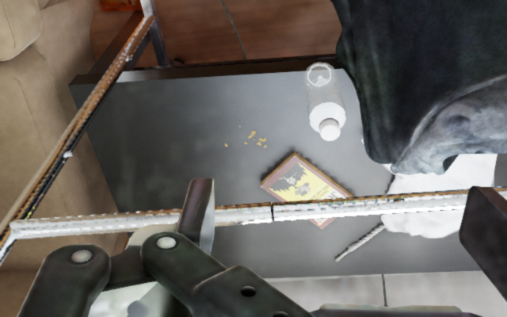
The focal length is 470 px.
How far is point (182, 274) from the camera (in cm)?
10.0
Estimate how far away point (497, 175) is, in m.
0.974
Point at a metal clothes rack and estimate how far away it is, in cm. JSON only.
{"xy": [44, 177], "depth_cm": 60.6}
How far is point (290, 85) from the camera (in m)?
0.873
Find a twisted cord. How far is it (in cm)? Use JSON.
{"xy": [370, 234], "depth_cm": 107.1}
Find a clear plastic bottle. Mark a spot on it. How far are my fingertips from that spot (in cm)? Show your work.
Where the fingertips would meet: at (333, 190), depth ≈ 17.1 cm
Clear plastic bottle: at (324, 104), depth ≈ 71.5 cm
Forward = object depth − fingertip depth = 71.5 − 17.1 = 54.4 cm
Right of the fingertips ≈ 7.9 cm
Down from the fingertips ≈ -9.4 cm
Total distance = √(forward² + right² + down²) = √(54.4² + 7.9² + (-9.4)²) = 55.8 cm
